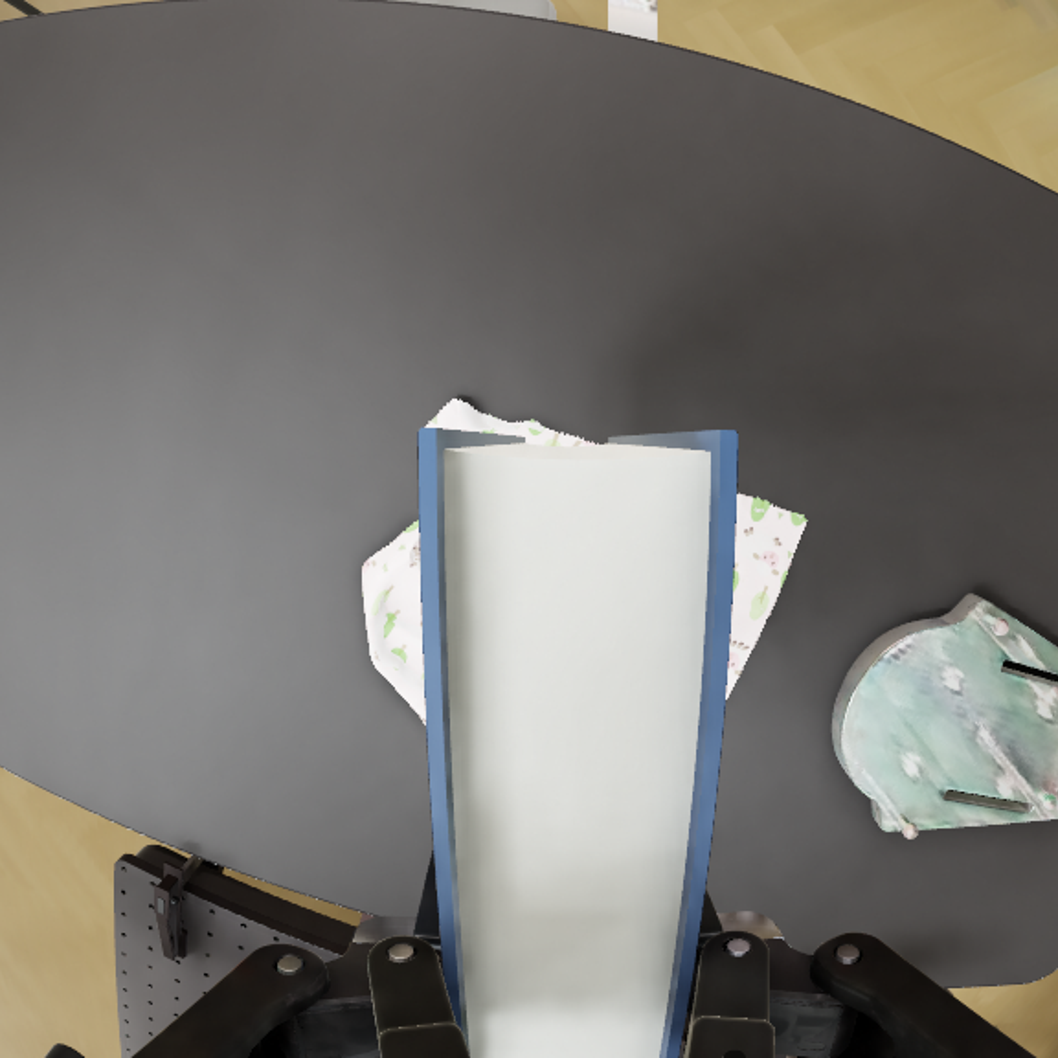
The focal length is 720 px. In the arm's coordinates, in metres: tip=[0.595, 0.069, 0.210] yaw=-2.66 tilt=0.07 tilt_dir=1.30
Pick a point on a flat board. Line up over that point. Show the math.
Flat board: pixel (930, 719)
Going straight down, the gripper lands at: (567, 635)
Error right in the picture ≈ 0.264 m
Error up in the picture ≈ -0.104 m
Picture right, in the arm's axes = (cos(yaw), sin(yaw)) = (cos(-2.66), sin(-2.66)) = (-0.886, -0.463)
Picture up, in the arm's axes = (-sin(yaw), cos(yaw)) = (0.463, -0.886)
Move = error right × picture right + error up × picture up = 0.264 × (-0.886, -0.463) + (-0.104) × (0.463, -0.886) = (-0.282, -0.030) m
Goal = tip + move = (0.595, 0.069) + (-0.282, -0.030) = (0.313, 0.039) m
Distance to move = √((-0.282)² + (-0.030)²) = 0.284 m
Lined up before moving (within 0.02 m)? 0.284 ≥ 0.02, so no
